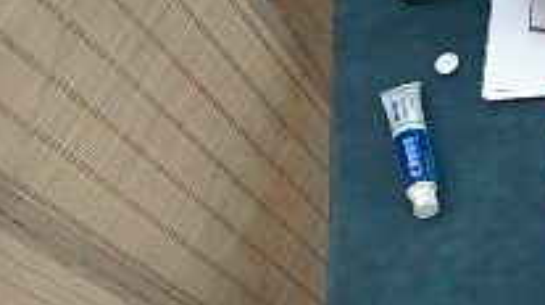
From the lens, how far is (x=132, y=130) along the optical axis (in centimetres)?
110.1

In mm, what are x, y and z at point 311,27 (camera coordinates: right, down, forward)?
(92, -286, 1881)

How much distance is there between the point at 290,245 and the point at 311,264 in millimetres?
85

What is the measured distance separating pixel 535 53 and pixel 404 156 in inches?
8.04

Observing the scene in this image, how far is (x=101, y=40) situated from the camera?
1031mm

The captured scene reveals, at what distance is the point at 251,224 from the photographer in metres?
1.330

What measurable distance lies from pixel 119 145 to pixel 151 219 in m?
0.130

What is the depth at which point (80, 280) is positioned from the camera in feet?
3.345

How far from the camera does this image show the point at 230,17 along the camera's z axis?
3.895 ft

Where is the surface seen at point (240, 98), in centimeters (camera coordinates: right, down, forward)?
(-4.7, -8.1, 124.2)

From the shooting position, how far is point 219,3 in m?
1.166

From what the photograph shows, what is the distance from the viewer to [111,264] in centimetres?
111.9

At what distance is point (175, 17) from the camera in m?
1.111

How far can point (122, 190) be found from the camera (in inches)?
43.76

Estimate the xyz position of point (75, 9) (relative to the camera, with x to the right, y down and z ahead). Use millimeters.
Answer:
(-233, -169, 994)
